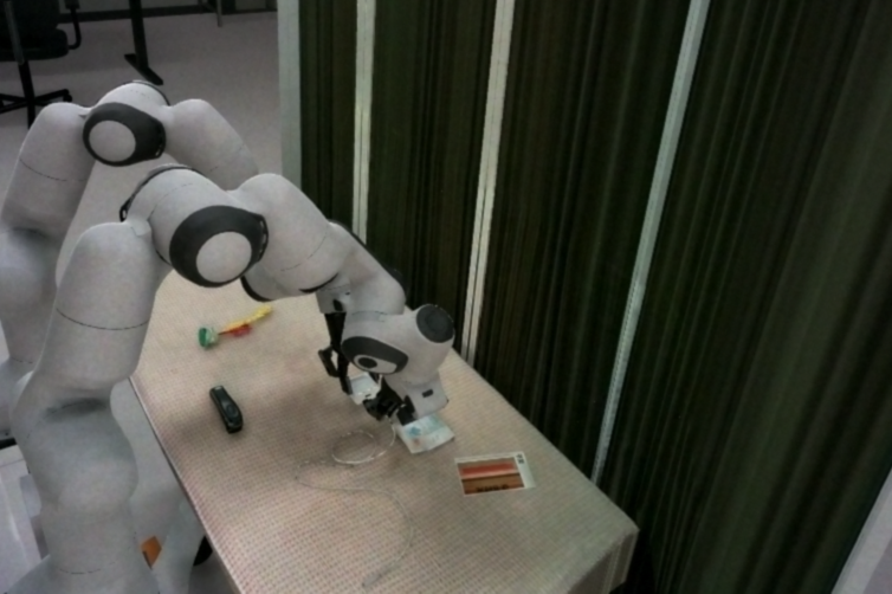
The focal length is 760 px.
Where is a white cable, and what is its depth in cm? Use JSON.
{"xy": [369, 582], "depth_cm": 121.0}
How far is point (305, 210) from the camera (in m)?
1.029
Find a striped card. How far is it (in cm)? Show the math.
Location: (492, 475)
Endpoints: (459, 477), (529, 468)
Apparent span = √((529 - 459)² + (477 - 468)²) = 71 px
Actual span ≈ 13.9 cm
Depth = focal length × actual span / apparent span = 760 × 13.9 / 71 = 148.8 cm
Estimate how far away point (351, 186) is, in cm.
213.4
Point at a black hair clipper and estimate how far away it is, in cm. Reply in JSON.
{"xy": [218, 398], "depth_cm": 151.6}
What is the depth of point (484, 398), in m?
1.623
